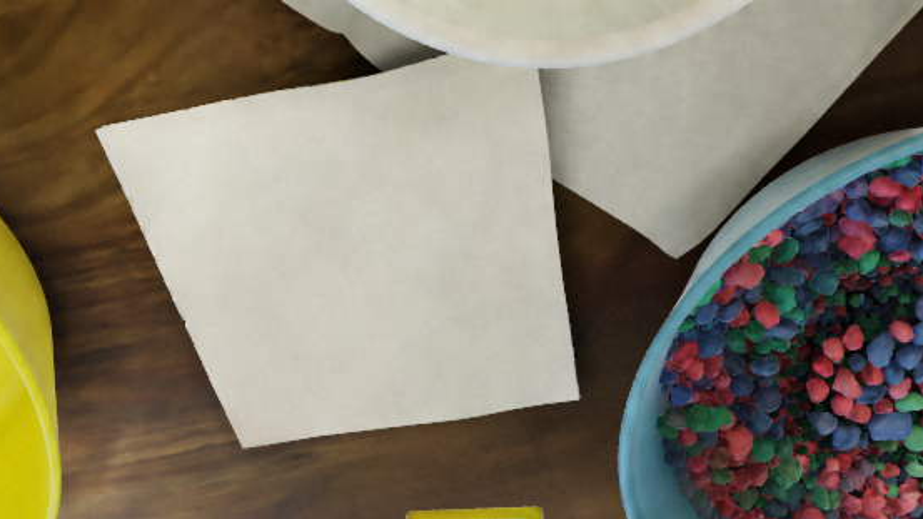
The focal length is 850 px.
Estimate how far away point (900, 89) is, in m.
0.23
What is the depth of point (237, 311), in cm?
26.8
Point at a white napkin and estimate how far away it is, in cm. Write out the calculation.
Position in the image: (448, 249)
Edge pixels: (167, 283), (555, 219)
Size in pixels = √((555 − 167)² + (283 − 219)²) = 393 px
Physical size ≈ 12.1 cm
Distance from the camera = focal length × physical size ÷ size in pixels = 850 × 12.1 ÷ 393 = 26.2 cm
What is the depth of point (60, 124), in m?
0.24
